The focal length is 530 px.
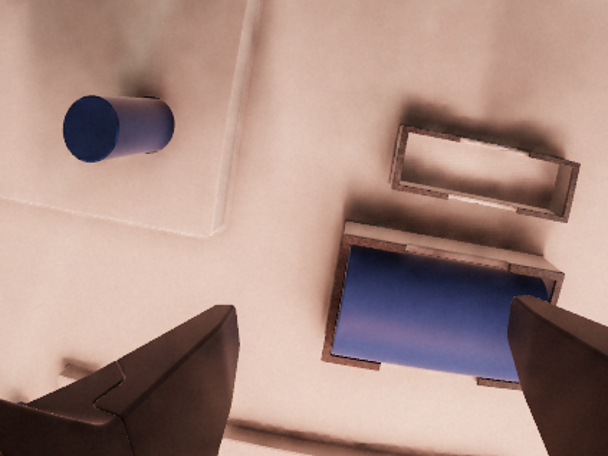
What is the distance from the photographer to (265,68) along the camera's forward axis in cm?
15.8

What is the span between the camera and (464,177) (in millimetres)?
158

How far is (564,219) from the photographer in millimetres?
144

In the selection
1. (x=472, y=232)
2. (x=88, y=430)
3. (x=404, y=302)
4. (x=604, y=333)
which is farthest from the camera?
(x=472, y=232)

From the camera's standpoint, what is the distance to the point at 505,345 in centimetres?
13.4

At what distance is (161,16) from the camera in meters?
0.145

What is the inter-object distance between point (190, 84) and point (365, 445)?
136mm

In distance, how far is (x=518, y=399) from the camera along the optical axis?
0.171 m

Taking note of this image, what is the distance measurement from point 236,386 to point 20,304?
0.090 metres

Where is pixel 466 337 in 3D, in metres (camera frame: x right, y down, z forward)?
(0.043, 0.029, 0.134)

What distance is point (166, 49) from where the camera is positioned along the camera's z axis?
0.481 feet

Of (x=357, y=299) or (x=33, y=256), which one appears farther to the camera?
(x=33, y=256)

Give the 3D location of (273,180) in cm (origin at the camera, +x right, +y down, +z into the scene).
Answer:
(-0.9, -1.5, 16.5)

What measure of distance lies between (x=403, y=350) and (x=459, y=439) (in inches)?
2.58

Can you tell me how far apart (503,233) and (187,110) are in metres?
0.104

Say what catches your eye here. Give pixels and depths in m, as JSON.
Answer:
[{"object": "short blue cylinder", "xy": [138, 122], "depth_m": 0.128}]

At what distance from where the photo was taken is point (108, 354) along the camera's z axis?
0.185 meters

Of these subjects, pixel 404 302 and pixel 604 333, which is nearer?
pixel 604 333
